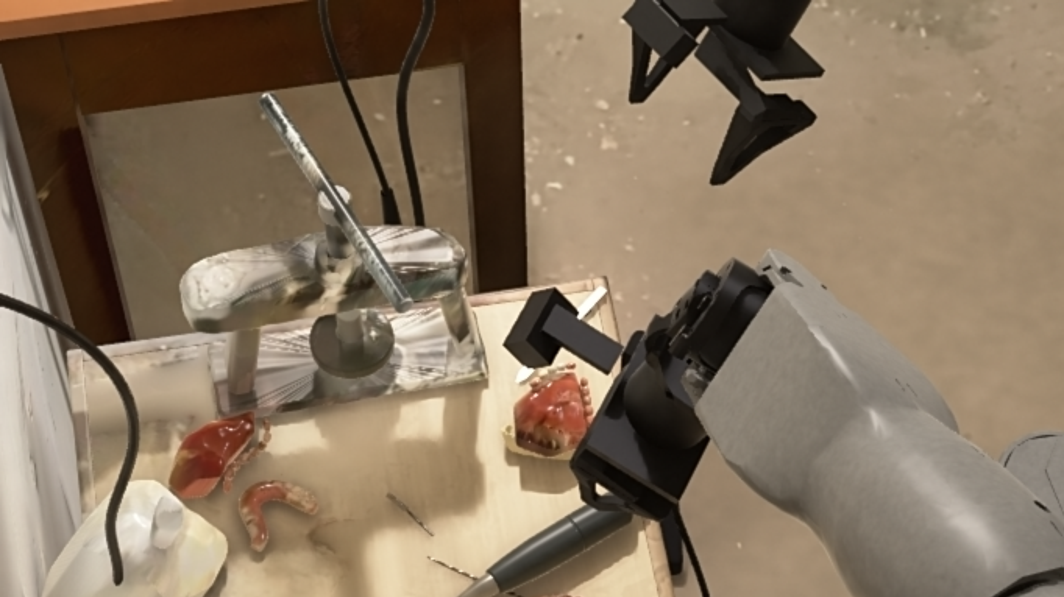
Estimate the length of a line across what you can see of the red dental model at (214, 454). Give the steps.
Physical span: about 7.5 cm
Opposite edges: (179, 497), (252, 411)
Apparent span = sqrt((252 - 179)^2 + (497 - 411)^2) = 113 px
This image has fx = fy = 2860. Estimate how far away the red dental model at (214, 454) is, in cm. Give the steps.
Depth = focal length * physical span / apparent span = 2860 * 7.5 / 113 = 189.8 cm
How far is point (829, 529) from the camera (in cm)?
144.5
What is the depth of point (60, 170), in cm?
215.2
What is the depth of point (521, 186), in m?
2.27
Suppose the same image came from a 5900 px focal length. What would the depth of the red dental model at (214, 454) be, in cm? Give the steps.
Depth = focal length * physical span / apparent span = 5900 * 7.5 / 113 = 391.6 cm
